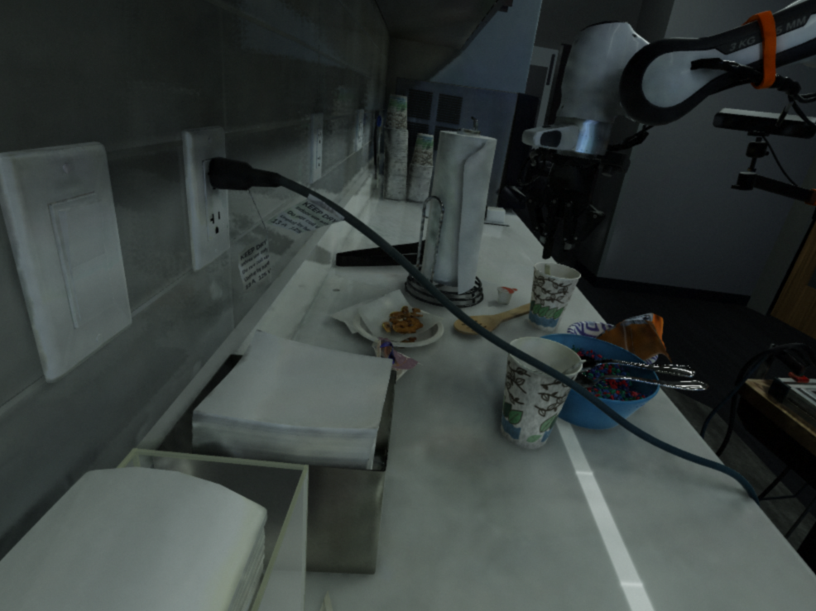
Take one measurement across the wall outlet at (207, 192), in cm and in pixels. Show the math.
Real size ≈ 11.4 cm
Opposite edges: (202, 127), (213, 261)
Apparent size = √((213 − 202)² + (261 − 127)²) = 134 px
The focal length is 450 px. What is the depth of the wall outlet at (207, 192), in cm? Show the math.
Distance = focal length × real size ÷ apparent size = 450 × 11.4 ÷ 134 = 38.3 cm
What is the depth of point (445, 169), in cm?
82.5
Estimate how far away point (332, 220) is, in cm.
41.9
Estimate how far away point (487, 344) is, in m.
0.780
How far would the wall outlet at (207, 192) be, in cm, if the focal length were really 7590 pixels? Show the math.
Distance = focal length × real size ÷ apparent size = 7590 × 11.4 ÷ 134 = 645.7 cm
